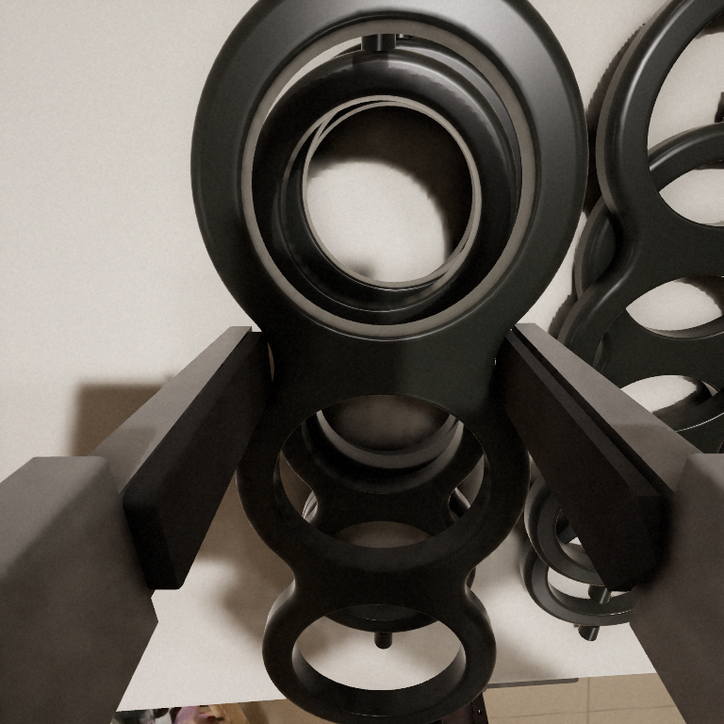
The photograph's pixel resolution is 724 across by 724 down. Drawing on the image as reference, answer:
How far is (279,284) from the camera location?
71mm

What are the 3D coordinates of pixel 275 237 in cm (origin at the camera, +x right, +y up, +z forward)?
(-2.0, 2.8, 9.6)

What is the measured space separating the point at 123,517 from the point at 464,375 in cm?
5.5

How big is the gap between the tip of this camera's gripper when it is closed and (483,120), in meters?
0.05

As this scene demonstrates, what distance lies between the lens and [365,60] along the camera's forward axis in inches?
3.24

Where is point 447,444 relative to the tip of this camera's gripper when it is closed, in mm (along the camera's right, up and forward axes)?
(22, -25, 46)

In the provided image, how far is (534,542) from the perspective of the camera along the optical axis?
13.9cm

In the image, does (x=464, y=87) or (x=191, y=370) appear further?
(x=464, y=87)

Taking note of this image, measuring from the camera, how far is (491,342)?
73 millimetres

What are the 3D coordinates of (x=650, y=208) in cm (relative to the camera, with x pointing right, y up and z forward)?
(6.6, 3.5, 9.7)

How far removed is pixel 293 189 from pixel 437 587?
0.10m

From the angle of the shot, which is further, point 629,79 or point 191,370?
point 629,79

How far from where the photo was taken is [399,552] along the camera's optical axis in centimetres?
9.9

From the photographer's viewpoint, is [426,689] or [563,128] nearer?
[563,128]

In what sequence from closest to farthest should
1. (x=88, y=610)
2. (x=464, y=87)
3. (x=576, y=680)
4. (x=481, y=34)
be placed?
1. (x=88, y=610)
2. (x=481, y=34)
3. (x=464, y=87)
4. (x=576, y=680)

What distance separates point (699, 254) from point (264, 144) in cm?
10.3

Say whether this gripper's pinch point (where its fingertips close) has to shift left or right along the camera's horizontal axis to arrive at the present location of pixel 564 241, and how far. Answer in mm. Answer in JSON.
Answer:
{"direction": "right", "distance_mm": 28}

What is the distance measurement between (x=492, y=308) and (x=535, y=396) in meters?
0.02

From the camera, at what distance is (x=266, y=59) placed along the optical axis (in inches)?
2.25

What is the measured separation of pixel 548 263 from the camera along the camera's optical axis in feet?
0.22

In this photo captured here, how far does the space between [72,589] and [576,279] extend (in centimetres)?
12.3

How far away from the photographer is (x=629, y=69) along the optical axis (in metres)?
0.09

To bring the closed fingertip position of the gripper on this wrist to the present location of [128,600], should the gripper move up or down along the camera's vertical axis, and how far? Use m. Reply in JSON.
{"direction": "down", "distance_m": 0.022}

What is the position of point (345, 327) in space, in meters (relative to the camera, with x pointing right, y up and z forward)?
(-0.003, 0.006, 0.074)

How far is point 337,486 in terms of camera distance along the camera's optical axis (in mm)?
124

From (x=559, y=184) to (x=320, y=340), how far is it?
0.144 feet

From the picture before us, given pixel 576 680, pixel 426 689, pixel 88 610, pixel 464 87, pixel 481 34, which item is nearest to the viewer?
pixel 88 610
